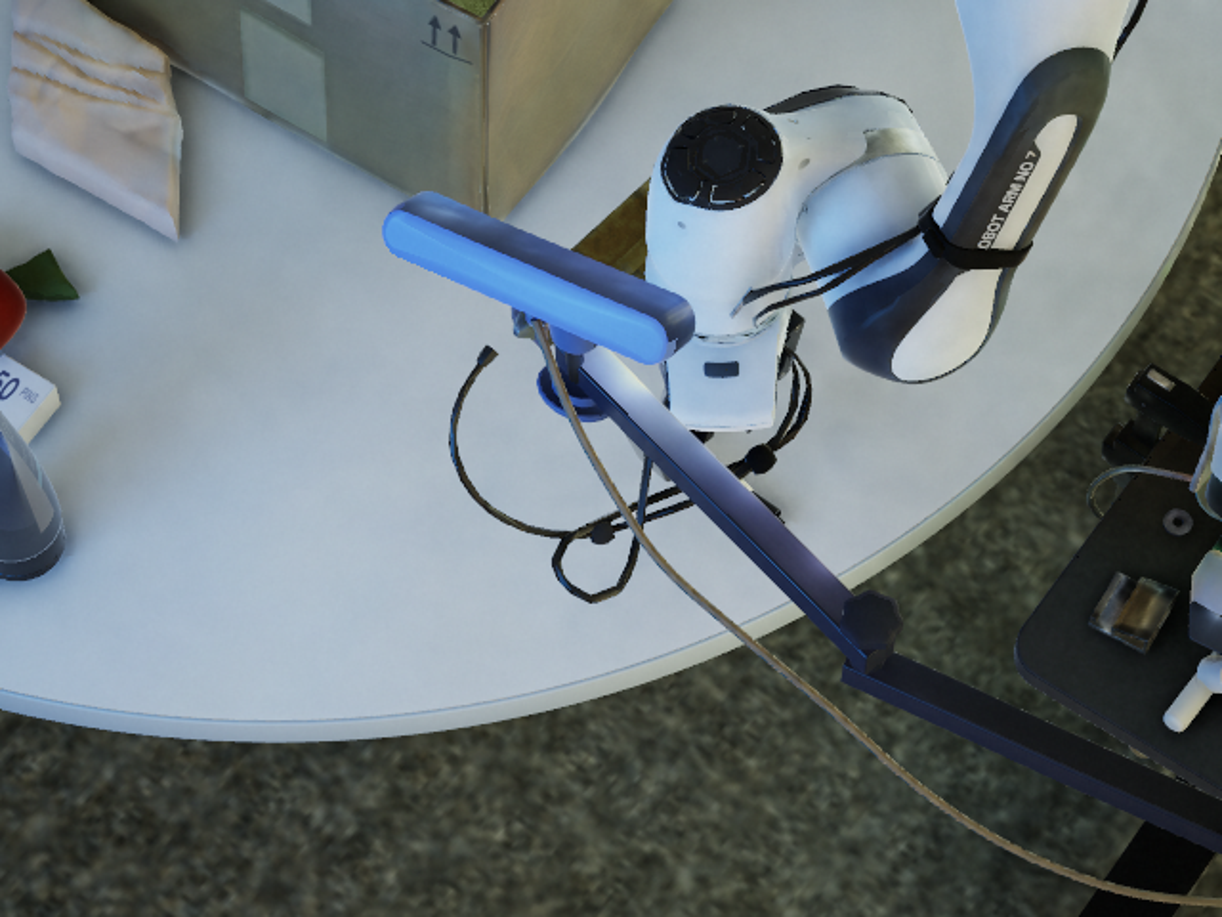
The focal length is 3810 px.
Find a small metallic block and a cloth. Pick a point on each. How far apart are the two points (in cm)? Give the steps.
Small metallic block: at (1142, 602), depth ≈ 244.0 cm
Cloth: at (104, 104), depth ≈ 261.7 cm
Gap in the image plane ≈ 76.7 cm
Depth gap = 261.7 − 244.0 = 17.7 cm
Total distance = √(gap in the image plane² + depth gap²) = √(76.7² + 17.7²) = 78.7 cm
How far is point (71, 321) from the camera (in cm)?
257.4
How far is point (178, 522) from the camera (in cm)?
250.3
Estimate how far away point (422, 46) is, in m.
2.445
